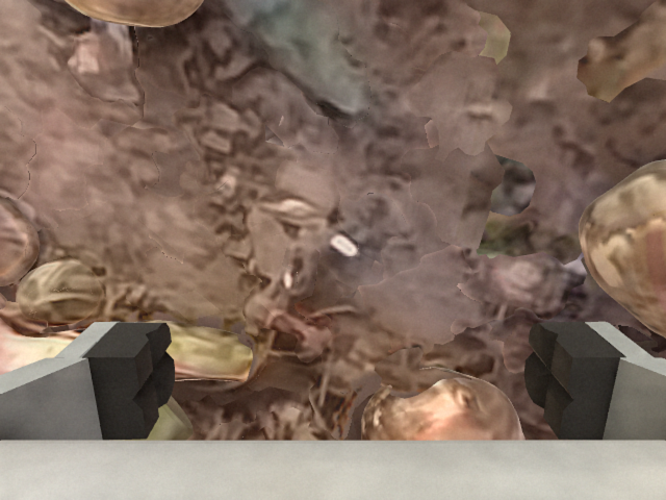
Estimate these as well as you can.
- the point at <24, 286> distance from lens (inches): 6.5
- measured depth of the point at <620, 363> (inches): 3.2
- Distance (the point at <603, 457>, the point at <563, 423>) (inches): 1.8
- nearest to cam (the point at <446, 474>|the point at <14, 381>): point at <446, 474>
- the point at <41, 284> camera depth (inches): 6.5
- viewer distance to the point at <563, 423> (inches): 3.4
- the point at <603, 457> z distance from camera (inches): 1.8
